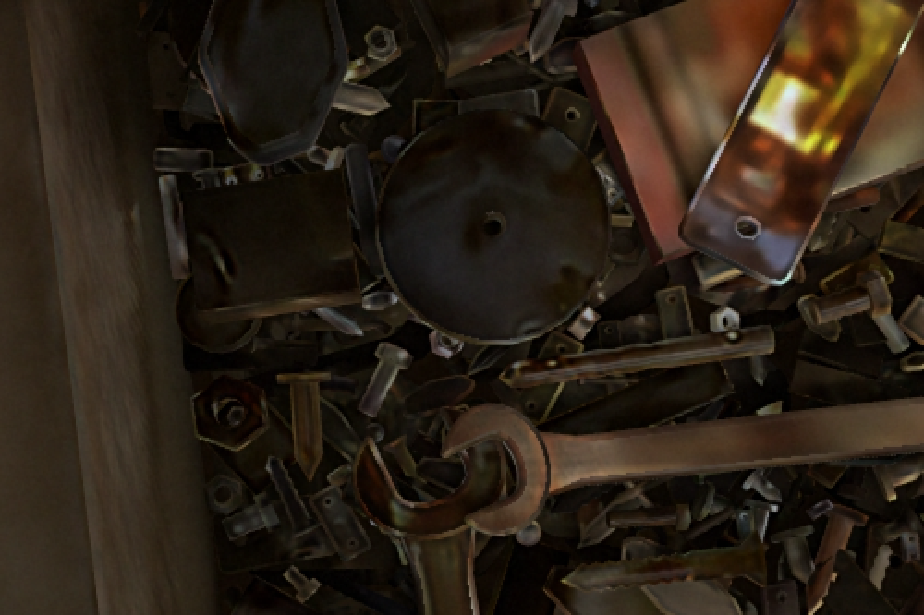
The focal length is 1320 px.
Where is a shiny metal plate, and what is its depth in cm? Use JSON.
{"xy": [810, 154], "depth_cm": 23.8}
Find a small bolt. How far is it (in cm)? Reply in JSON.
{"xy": [873, 290], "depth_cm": 24.9}
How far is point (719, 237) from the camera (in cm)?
23.8
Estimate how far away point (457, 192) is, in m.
0.252
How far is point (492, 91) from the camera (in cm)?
26.6
